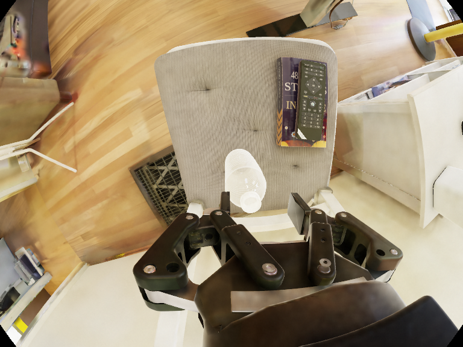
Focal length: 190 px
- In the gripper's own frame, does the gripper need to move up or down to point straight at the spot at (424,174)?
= down
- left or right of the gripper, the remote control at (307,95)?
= right
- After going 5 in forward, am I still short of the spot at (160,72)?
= Yes
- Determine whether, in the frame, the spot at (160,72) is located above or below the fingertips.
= Above
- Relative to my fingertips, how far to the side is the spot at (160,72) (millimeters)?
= 178 to the left
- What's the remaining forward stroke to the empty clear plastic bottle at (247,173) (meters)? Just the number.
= 0.101
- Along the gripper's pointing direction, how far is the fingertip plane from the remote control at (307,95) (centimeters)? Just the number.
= 19.8
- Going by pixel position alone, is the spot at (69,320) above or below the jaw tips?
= Below
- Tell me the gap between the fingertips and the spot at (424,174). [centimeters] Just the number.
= 43.5
